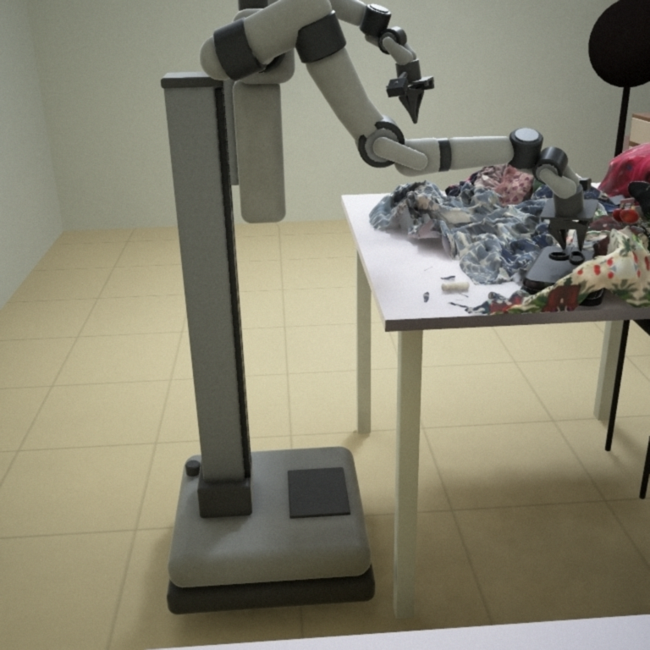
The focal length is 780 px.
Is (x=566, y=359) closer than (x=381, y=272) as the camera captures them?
No

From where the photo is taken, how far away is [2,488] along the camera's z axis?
2.391 m

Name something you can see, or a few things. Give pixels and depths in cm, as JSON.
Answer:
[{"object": "blue floral fabric", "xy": [464, 228], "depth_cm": 191.8}, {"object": "blue floral offcut", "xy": [498, 300], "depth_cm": 154.9}]

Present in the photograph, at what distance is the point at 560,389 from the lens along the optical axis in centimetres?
288.2

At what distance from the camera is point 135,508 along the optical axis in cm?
228.9

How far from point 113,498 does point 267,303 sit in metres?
1.551

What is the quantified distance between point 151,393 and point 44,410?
0.382m

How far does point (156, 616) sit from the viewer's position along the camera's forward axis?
74.68 inches

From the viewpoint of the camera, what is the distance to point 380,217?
206.2cm

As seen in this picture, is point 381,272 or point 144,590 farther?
point 144,590

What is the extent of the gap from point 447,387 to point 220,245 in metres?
1.479

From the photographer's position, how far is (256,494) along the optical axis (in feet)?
6.551

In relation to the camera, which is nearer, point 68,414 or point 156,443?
point 156,443

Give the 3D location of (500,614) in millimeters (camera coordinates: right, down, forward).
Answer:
(421, 696, 1878)

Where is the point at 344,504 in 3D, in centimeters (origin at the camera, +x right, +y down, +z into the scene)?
(4.7, 44.5, 193.8)

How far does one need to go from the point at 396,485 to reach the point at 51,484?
1.208 m

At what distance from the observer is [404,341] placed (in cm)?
157.2

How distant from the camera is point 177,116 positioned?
1553mm
